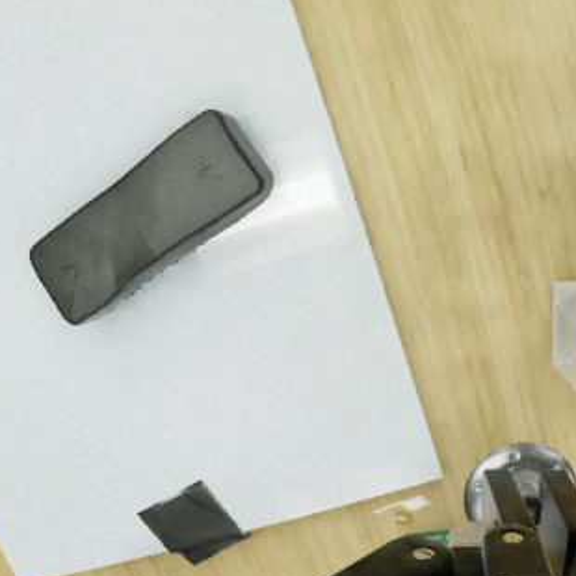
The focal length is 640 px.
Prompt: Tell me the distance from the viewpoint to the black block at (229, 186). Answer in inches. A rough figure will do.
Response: The camera is 12 in from the black block at (229, 186).

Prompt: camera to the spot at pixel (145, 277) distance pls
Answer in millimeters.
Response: 327 mm.

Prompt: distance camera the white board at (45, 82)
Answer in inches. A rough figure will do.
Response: Estimated at 13 in.

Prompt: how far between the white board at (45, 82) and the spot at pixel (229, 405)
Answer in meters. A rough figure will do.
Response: 0.21 m

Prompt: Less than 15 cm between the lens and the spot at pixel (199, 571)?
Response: no

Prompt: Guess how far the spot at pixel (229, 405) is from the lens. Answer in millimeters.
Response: That's 341 mm.

